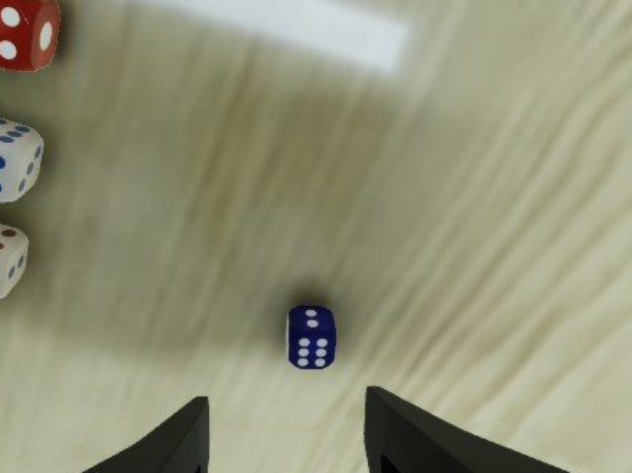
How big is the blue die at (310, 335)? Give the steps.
Real size ≈ 1.6 cm
Endpoints: (310, 304), (310, 368)
Size in pixels = 368 - 304 = 64 px
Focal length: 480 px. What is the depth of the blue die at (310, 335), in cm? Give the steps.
Distance = focal length * real size / size in pixels = 480 * 1.6 / 64 = 12.0 cm
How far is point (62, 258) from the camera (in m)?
0.124
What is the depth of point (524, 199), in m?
0.116
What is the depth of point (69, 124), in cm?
10.9
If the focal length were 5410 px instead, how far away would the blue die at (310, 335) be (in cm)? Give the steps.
Distance = focal length * real size / size in pixels = 5410 * 1.6 / 64 = 135.2 cm
